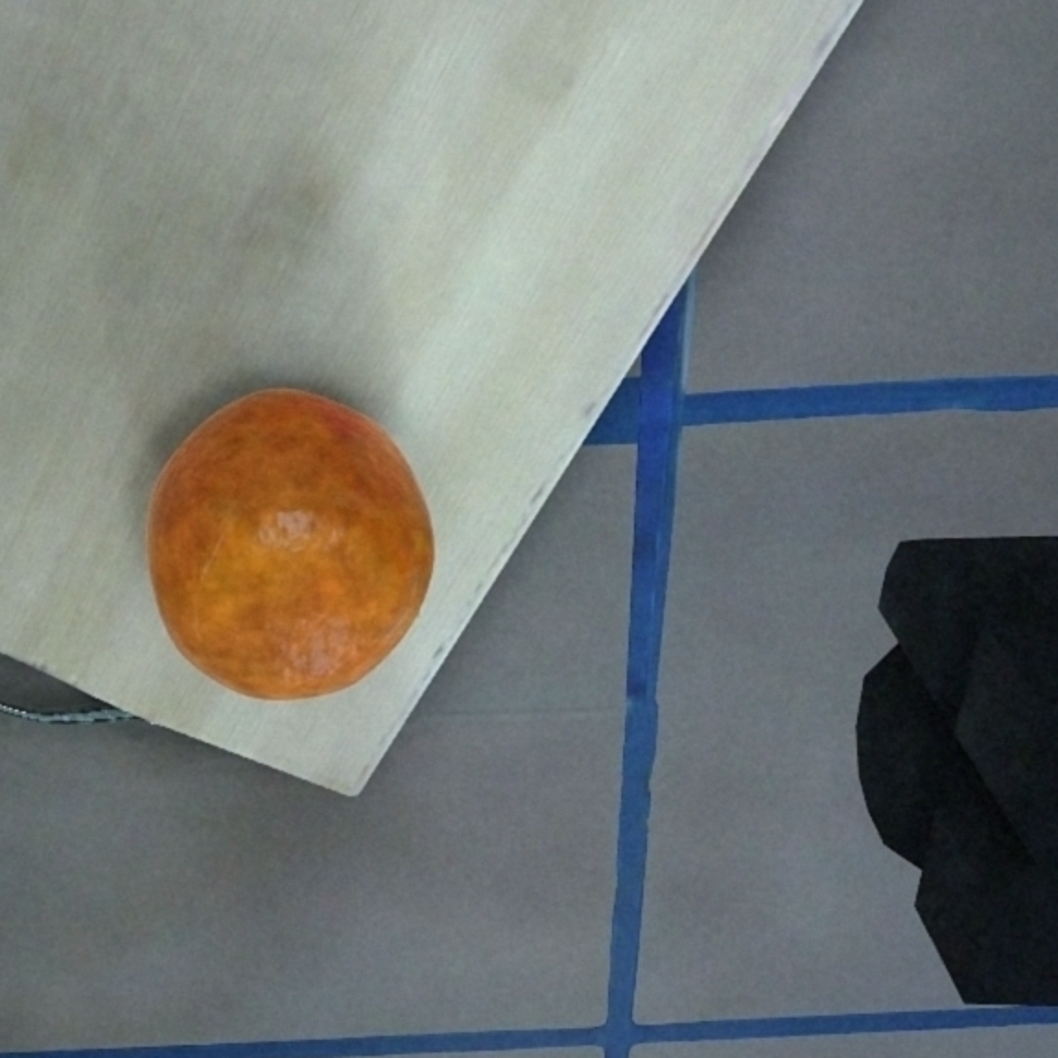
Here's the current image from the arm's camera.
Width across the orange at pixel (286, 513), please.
It measures about 7 centimeters.
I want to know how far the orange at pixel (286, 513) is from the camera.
Estimated at 34 centimeters.
